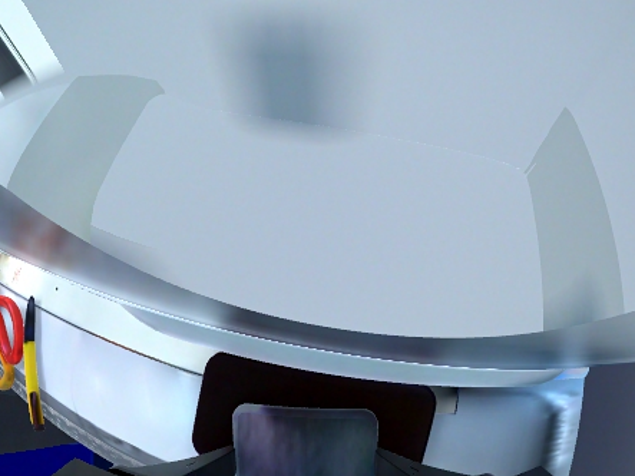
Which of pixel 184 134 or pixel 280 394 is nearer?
pixel 184 134

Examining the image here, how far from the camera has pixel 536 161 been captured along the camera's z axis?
0.132 m

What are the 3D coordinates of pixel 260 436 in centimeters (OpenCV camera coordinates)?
(-3.0, 10.4, 12.9)

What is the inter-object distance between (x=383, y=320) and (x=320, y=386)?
0.278 ft

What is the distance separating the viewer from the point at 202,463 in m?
0.095

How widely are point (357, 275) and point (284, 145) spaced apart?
0.077 m

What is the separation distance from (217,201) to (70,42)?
139mm

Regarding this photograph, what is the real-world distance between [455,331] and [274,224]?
9.2 centimetres

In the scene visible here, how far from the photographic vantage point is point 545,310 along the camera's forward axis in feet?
0.363

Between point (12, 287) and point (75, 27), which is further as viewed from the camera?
point (12, 287)

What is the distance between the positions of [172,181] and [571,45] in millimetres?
196

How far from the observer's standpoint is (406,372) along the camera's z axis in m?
0.087

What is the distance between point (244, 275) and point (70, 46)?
172mm

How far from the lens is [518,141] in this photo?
132mm

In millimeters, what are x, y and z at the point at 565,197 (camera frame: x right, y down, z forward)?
(118, -21, 106)

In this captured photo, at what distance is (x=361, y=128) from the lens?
0.503 feet

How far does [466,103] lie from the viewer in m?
0.123

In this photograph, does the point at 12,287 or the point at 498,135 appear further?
the point at 12,287

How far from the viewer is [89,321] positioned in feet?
0.658

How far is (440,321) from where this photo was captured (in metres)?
0.114

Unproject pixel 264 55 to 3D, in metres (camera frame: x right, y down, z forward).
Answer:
(-0.025, -0.086, 0.120)

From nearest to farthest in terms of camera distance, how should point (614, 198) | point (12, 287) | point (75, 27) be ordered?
1. point (614, 198)
2. point (75, 27)
3. point (12, 287)

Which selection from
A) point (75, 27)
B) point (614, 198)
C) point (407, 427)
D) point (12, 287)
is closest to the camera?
point (614, 198)
